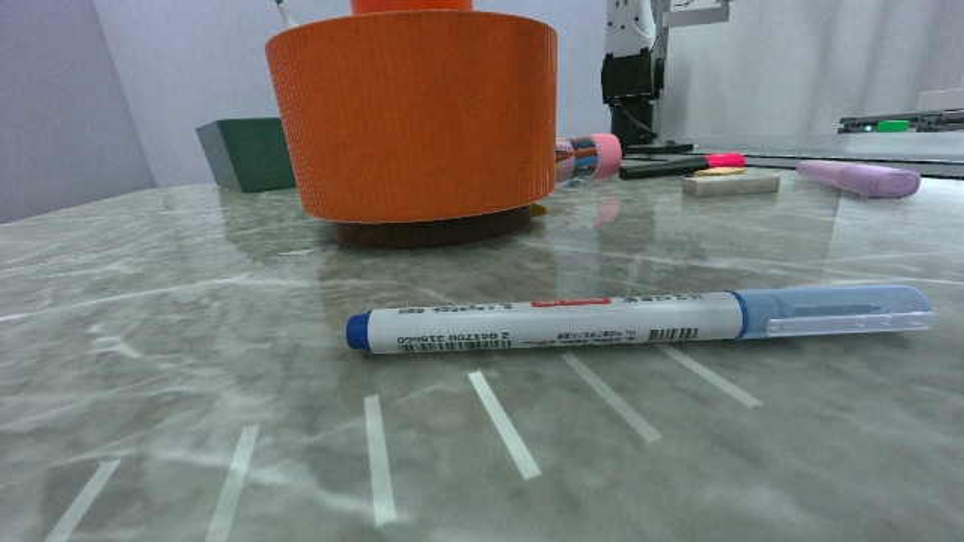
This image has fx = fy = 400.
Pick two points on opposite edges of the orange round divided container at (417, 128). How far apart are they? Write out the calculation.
Actual size ≈ 12.8 cm
Opposite edges: (282, 124), (555, 124)
Size in pixels = 555 − 282 = 273 px
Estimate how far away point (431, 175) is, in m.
0.168
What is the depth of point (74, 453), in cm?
7.5
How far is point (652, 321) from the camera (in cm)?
9.2
